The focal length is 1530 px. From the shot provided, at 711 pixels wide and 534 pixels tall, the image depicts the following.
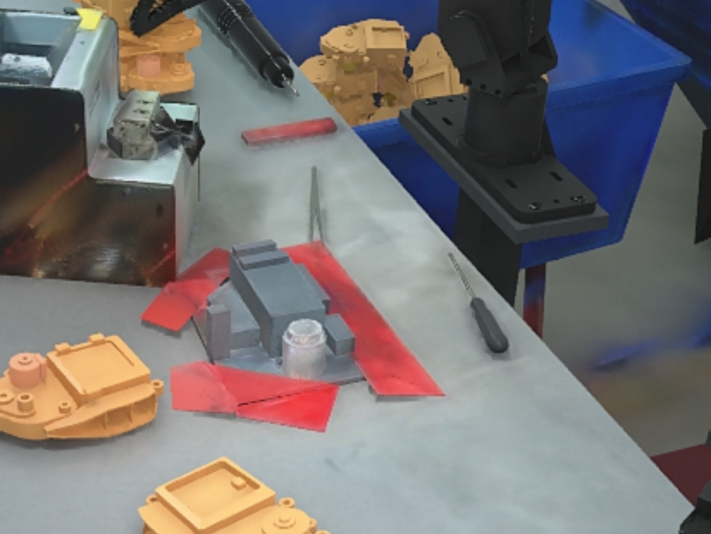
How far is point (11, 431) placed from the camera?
0.88 m

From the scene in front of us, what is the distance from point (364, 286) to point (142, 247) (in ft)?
0.51

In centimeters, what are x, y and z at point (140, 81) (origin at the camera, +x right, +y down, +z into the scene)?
(-18.0, -15.5, 127.7)

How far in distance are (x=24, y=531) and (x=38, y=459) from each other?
6.1 cm

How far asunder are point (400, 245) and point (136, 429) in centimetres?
28.3

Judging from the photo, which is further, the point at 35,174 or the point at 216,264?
the point at 216,264

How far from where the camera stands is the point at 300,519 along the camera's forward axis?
80.3cm

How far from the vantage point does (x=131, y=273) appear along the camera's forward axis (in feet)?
3.39

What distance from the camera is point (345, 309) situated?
1.02m

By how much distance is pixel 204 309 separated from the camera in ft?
3.33

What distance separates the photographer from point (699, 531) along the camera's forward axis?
2.008 ft

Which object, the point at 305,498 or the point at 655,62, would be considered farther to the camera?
the point at 655,62

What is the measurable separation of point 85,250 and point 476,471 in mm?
311

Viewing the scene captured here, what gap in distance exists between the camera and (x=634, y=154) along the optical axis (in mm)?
1622

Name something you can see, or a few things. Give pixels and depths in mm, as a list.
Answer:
- small hand screwdriver [486,326]: 1007 mm
- screw feeder machine [30,181]: 1000 mm
- black electric screwdriver [217,9]: 1392 mm
- grey jig [262,310]: 971 mm
- red rectangular bar [305,130]: 1245 mm

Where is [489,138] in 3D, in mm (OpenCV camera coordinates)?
(104, -100, 1186)

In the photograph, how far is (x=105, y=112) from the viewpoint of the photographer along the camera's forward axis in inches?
41.34
